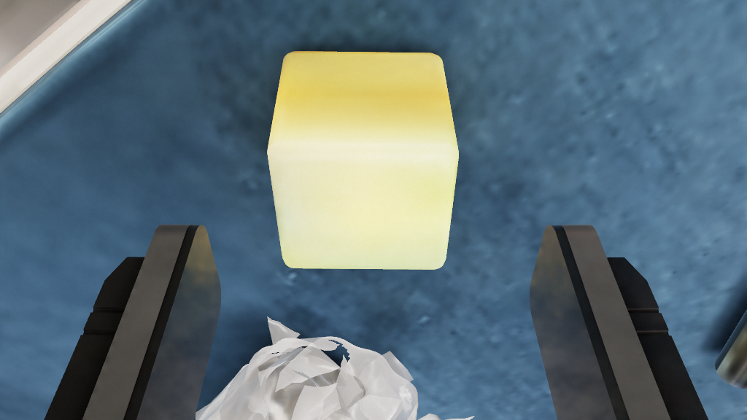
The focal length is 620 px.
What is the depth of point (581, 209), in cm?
17.2
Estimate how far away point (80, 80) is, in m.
0.145
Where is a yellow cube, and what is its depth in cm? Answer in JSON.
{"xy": [346, 195], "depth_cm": 11.9}
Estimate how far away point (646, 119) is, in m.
0.151
